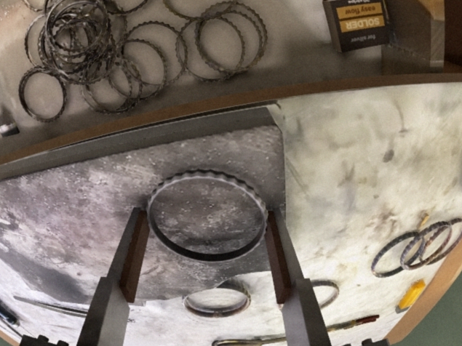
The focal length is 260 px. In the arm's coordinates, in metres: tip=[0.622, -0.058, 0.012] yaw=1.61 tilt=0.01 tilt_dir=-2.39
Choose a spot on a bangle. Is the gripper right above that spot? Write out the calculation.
Bangle: pixel (181, 37)
Going straight down, the gripper lands at: (206, 214)
Gap right in the picture: about -0.027 m
Gap up in the picture: about 0.079 m
Picture right, in the arm's axes = (cos(yaw), sin(yaw)) = (cos(1.61), sin(1.61)) = (-0.039, 0.999)
Picture up, in the arm's axes = (-sin(yaw), cos(yaw)) = (-0.999, -0.039)
Move = gap right * picture right + gap up * picture up = -0.027 * (-0.039, 0.999) + 0.079 * (-0.999, -0.039) = (-0.078, -0.030) m
Target = tip + move = (0.622, -0.058) + (-0.078, -0.030) = (0.544, -0.088) m
Distance to move = sqrt((-0.078)^2 + (-0.030)^2) = 0.084 m
Lined up (within 0.02 m)? 0.084 >= 0.02, so no
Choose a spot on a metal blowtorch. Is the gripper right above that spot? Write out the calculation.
Metal blowtorch: pixel (246, 343)
Going straight down, the gripper lands at: (206, 214)
Gap right in the picture: about 0.047 m
Gap up in the picture: about -0.245 m
Picture right, in the arm's axes = (cos(yaw), sin(yaw)) = (cos(1.61), sin(1.61)) = (-0.039, 0.999)
Picture up, in the arm's axes = (-sin(yaw), cos(yaw)) = (-0.999, -0.039)
Move = gap right * picture right + gap up * picture up = 0.047 * (-0.039, 0.999) + (-0.245) * (-0.999, -0.039) = (0.243, 0.057) m
Target = tip + move = (0.622, -0.058) + (0.243, 0.057) = (0.865, -0.001) m
Distance to move = sqrt(0.243^2 + 0.057^2) = 0.250 m
Lined up (within 0.02 m)? 0.250 >= 0.02, so no
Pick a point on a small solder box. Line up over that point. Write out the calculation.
Small solder box: pixel (351, 17)
Going straight down, the gripper lands at: (206, 214)
Gap right in the picture: about 0.139 m
Gap up in the picture: about 0.113 m
Picture right, in the arm's axes = (cos(yaw), sin(yaw)) = (cos(1.61), sin(1.61)) = (-0.039, 0.999)
Picture up, in the arm's axes = (-sin(yaw), cos(yaw)) = (-0.999, -0.039)
Move = gap right * picture right + gap up * picture up = 0.139 * (-0.039, 0.999) + 0.113 * (-0.999, -0.039) = (-0.118, 0.134) m
Target = tip + move = (0.622, -0.058) + (-0.118, 0.134) = (0.504, 0.076) m
Distance to move = sqrt((-0.118)^2 + 0.134^2) = 0.179 m
Lined up to begin with (within 0.02 m)? 0.179 >= 0.02, so no
